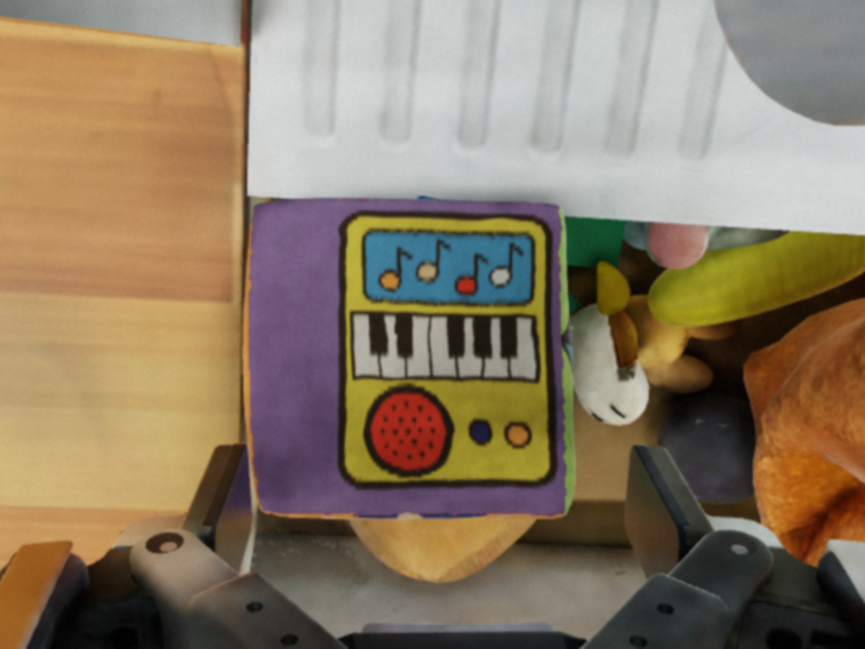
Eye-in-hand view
What's the z-distance of the surface at [311, 556] from the camera? Approx. 0.330 m.
How far forward is the surface at [702, 41], measured from the fingertips along where the gripper points? Approx. 0.029 m.
the move, not forward, that aims the claw at the surface at [702, 41]? 0.063 m to the right / 0.096 m up.
Tell me the sideways offset of the surface at [311, 556] relative to the end effector. 0.041 m to the left.
If the gripper were to line up with the surface at [81, 166], would it shift left or right? Left.
Need the vertical delta between the gripper's pointing axis and the surface at [81, 166] in end-effector coordinates. 0.068 m up.
